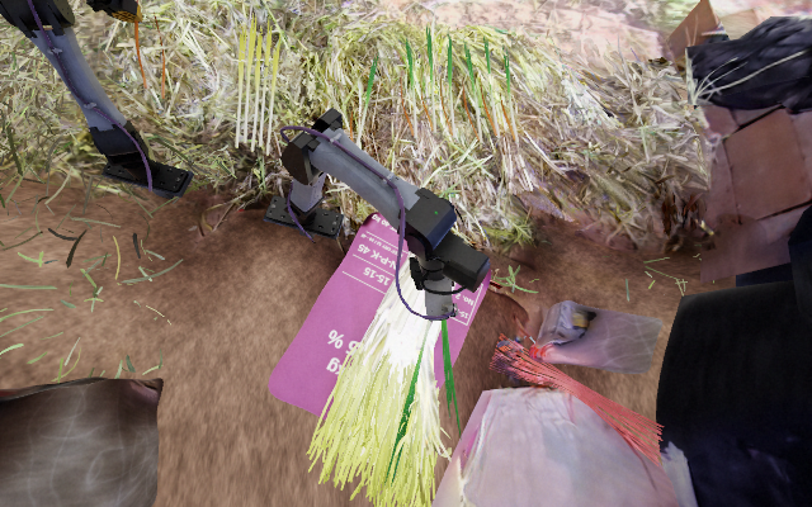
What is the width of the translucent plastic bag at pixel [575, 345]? 7.0 in.
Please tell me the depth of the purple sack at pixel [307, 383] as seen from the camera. 29.0 in.
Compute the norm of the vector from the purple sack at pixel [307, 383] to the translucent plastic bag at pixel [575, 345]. 28.9 in.
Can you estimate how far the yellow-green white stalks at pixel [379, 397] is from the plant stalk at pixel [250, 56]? 44.9 in.
